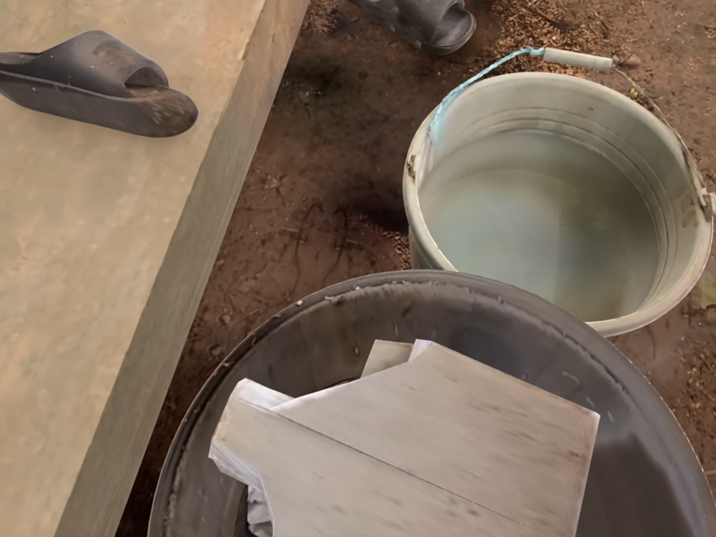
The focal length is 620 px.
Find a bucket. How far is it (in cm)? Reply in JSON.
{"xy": [521, 198], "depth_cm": 74.1}
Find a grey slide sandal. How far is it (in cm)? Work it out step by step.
Position in the image: (61, 82)
Edge pixels: (89, 124), (111, 33)
Apparent size = √((111 - 89)² + (124 - 33)²) = 94 px
True size ≈ 11.3 cm
Depth = focal length · true size / apparent size = 620 · 11.3 / 94 = 74.5 cm
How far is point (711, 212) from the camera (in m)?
0.621
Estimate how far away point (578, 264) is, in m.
0.702
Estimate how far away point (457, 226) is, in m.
0.723
